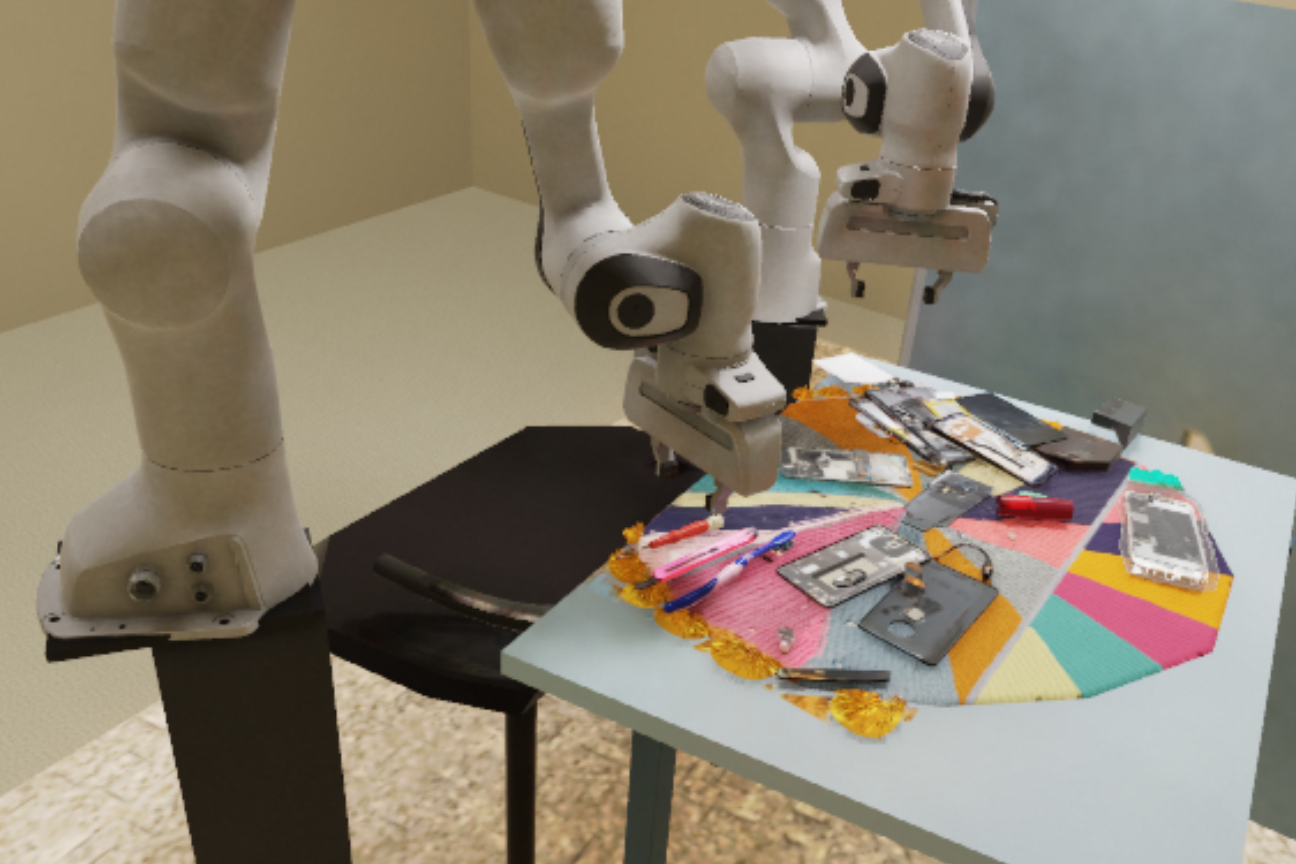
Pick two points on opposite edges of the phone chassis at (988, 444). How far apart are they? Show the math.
Physical size ≈ 15.9 cm
Edges: (941, 418), (1048, 478)
Size in the image = √((1048 − 941)² + (478 − 418)²) = 123 px
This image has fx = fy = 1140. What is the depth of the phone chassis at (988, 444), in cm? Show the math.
Distance from the camera = focal length × physical size ÷ size in the image = 1140 × 15.9 ÷ 123 = 147.4 cm
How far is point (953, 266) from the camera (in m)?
1.33
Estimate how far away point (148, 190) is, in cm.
76.1
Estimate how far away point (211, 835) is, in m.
1.09
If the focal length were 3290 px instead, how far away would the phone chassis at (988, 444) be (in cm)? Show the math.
Distance from the camera = focal length × physical size ÷ size in the image = 3290 × 15.9 ÷ 123 = 425.3 cm
